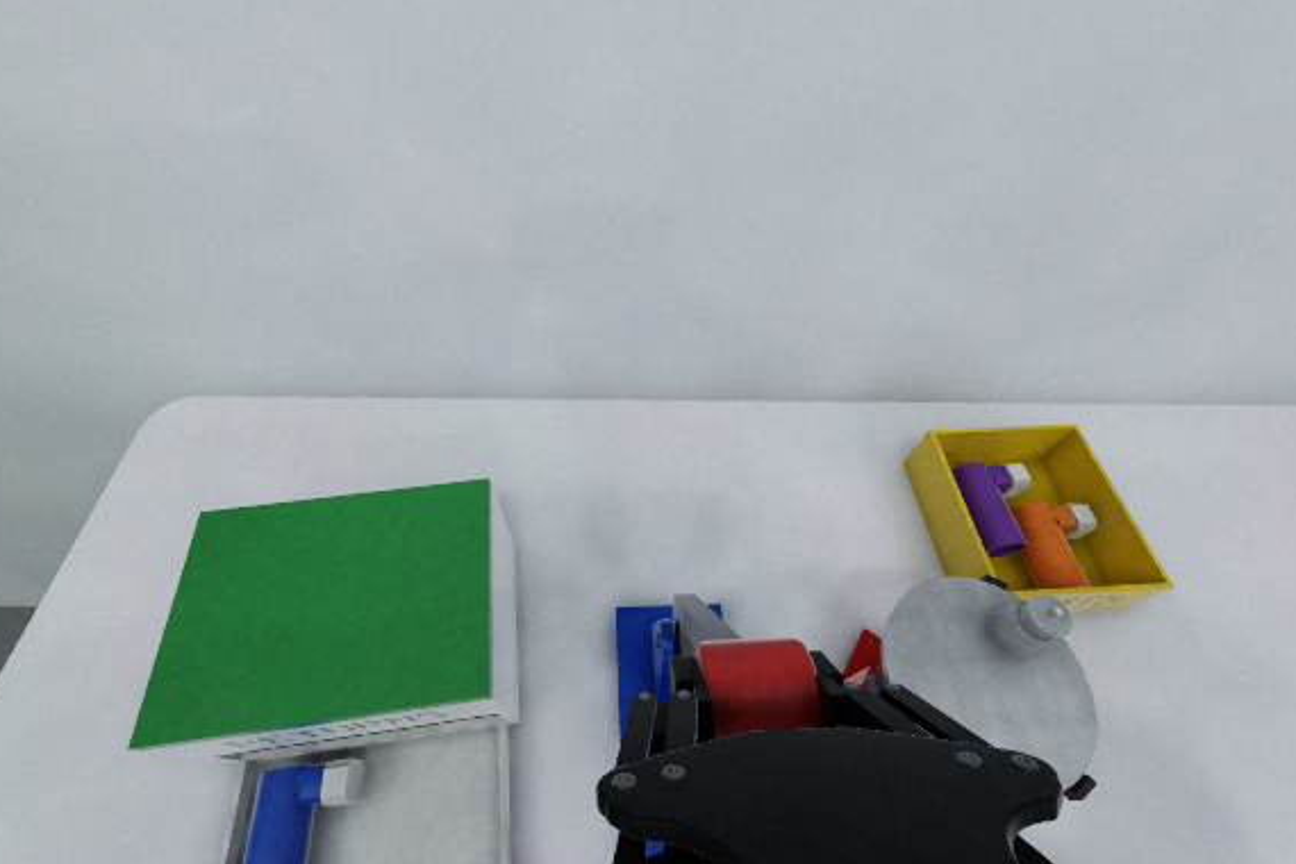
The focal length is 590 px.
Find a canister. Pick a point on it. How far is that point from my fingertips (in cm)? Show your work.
Where the fingertips would meet: at (746, 682), depth ≈ 18.4 cm
Canister: at (1042, 624), depth ≈ 28.5 cm
Forward = object depth - fingertip depth = 28.5 - 18.4 = 10.1 cm
Right of the fingertips ≈ 16.5 cm
Down from the fingertips ≈ 2.5 cm
Distance = √(forward² + right² + down²) = √(10.1² + 16.5² + 2.5²) = 19.5 cm
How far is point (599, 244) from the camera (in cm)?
40.4
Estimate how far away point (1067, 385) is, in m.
0.535
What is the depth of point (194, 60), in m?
0.305
